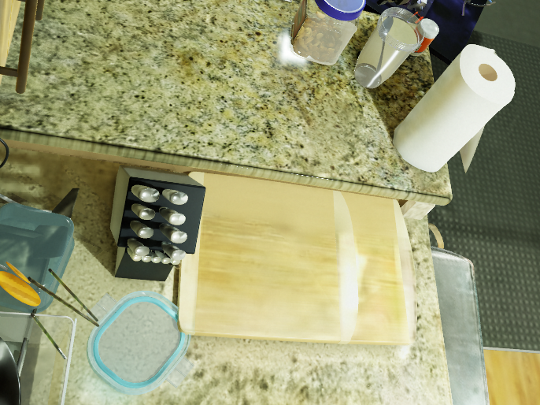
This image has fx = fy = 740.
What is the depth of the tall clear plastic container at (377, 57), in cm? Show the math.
Real size ≈ 19.8 cm
Opposite edges: (369, 88), (410, 11)
Size in the image = √((410 − 369)² + (88 − 11)²) = 87 px
Distance = focal length × real size / size in the image = 740 × 19.8 / 87 = 168.4 cm
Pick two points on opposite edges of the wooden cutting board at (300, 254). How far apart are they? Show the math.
Real size ≈ 32.9 cm
Opposite edges: (294, 341), (305, 185)
Size in the image = √((305 − 294)² + (341 − 185)²) = 156 px
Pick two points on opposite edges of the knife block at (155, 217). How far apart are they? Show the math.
Real size ≈ 19.8 cm
Opposite edges: (147, 280), (162, 170)
Size in the image = √((162 − 147)² + (280 − 170)²) = 111 px
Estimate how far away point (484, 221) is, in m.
2.897
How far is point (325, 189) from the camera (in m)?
1.593
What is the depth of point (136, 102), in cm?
141.5
